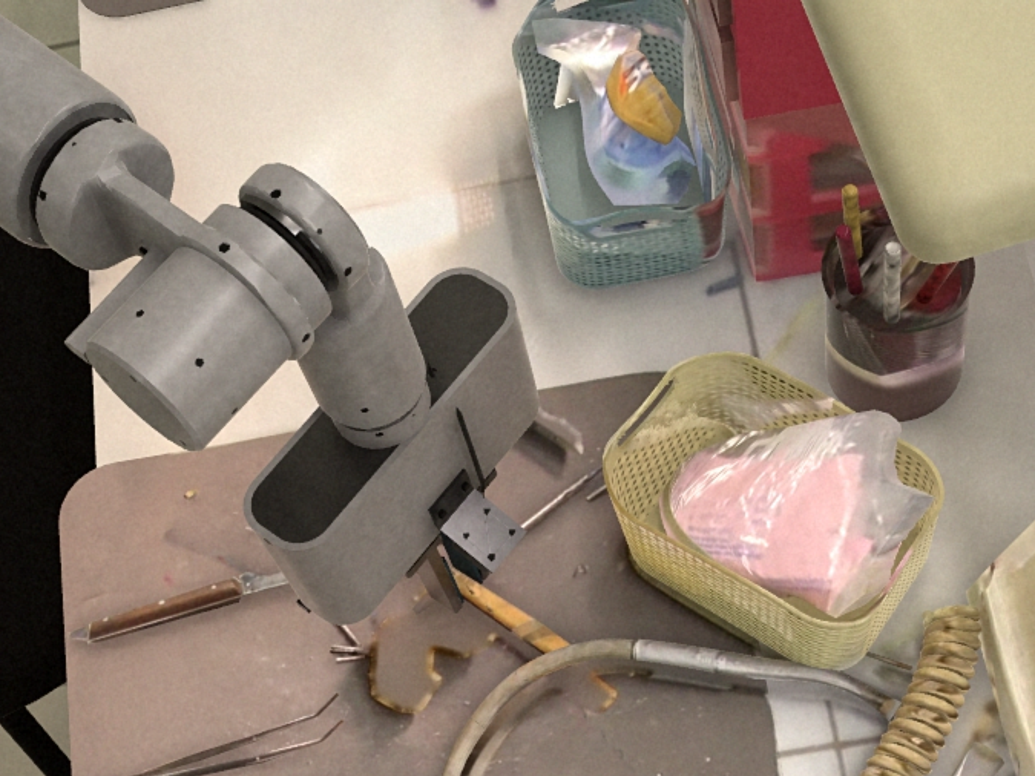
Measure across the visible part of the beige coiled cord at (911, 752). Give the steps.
Real span ≈ 3.0 cm
Edge pixels: (880, 739), (936, 762)
Apparent span = √((936 − 880)² + (762 − 739)²) = 61 px
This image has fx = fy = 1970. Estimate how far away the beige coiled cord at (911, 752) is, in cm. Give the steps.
Depth = focal length × real span / apparent span = 1970 × 3.0 / 61 = 96.9 cm
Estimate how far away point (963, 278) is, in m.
1.041
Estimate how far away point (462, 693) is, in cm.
106.0
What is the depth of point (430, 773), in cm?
104.4
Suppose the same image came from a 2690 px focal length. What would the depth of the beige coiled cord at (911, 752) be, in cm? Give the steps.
Depth = focal length × real span / apparent span = 2690 × 3.0 / 61 = 132.3 cm
